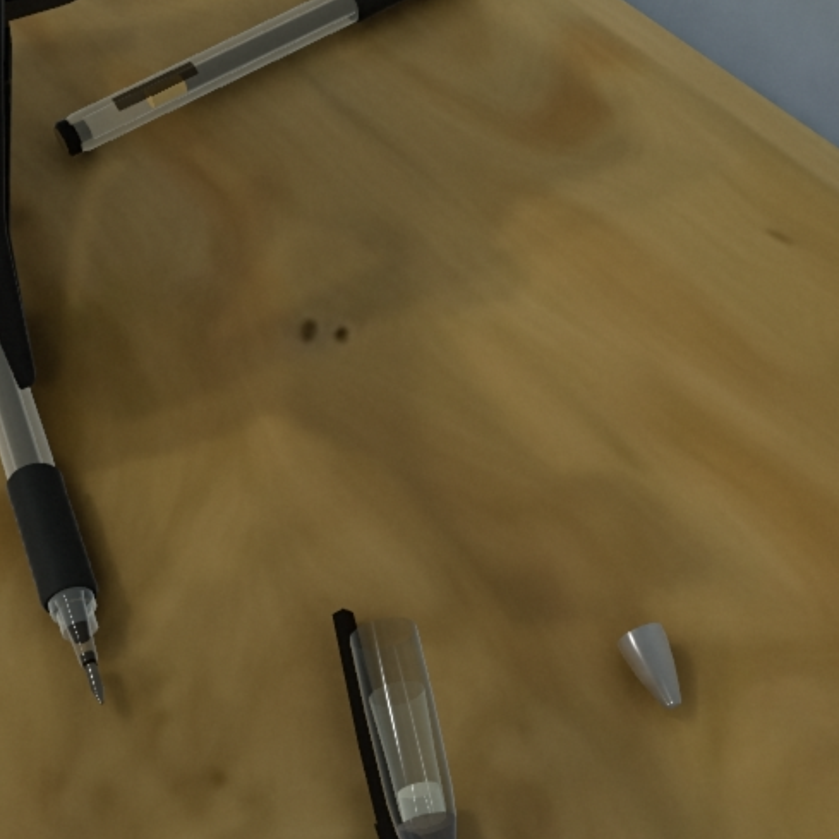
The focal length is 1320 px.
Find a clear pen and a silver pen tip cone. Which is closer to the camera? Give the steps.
Clear pen: pixel (230, 66), depth: about 33.0 cm
Silver pen tip cone: pixel (649, 663), depth: about 23.5 cm
Depths: 23.5 < 33.0
Answer: silver pen tip cone
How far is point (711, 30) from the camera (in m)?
0.34
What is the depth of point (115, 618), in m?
0.25
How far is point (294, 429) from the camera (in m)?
0.28
